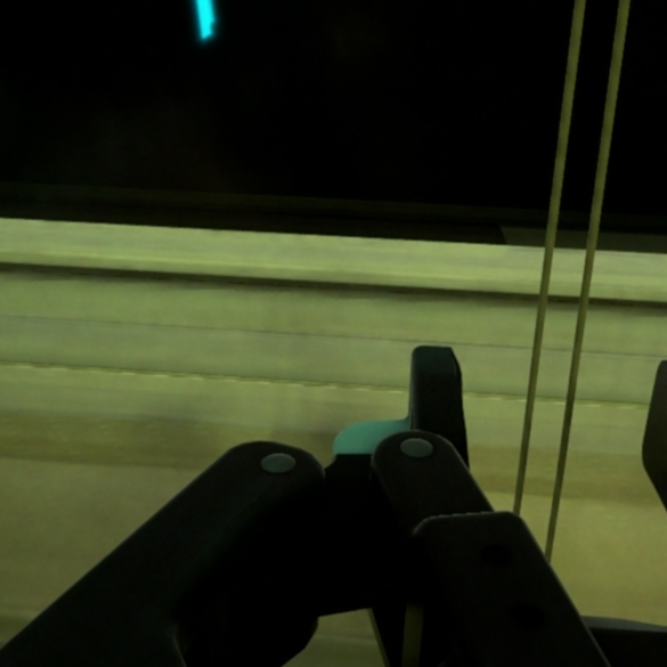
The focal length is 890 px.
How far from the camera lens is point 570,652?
78 millimetres

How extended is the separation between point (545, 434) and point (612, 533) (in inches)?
1.52

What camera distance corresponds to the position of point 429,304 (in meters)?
0.259

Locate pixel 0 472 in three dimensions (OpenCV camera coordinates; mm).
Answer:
(-101, 42, 273)

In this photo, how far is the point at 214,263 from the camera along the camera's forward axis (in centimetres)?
24.2

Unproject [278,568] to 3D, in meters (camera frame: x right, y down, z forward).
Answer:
(-0.007, 0.030, 0.114)

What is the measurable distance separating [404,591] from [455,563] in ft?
0.111

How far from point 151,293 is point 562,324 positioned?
12.2 centimetres

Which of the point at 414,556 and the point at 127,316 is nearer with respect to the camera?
the point at 414,556

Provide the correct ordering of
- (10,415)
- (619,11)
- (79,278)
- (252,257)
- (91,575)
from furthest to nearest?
(10,415)
(79,278)
(252,257)
(619,11)
(91,575)

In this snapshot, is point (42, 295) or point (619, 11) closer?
point (619, 11)

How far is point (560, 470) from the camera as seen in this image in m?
0.185

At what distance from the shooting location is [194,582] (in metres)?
0.092

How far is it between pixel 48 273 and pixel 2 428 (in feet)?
0.190

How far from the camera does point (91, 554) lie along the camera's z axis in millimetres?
246

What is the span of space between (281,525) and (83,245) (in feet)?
0.533

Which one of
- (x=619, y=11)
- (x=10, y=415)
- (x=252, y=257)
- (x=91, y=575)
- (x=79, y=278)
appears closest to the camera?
(x=91, y=575)

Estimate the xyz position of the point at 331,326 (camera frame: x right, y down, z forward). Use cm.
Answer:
(-0.1, -0.2, 26.7)

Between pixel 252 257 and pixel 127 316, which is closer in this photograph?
pixel 252 257

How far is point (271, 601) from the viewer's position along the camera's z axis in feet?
0.382

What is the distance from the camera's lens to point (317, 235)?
255mm

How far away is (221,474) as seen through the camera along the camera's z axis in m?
0.111

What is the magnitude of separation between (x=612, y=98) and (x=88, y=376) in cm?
19.4
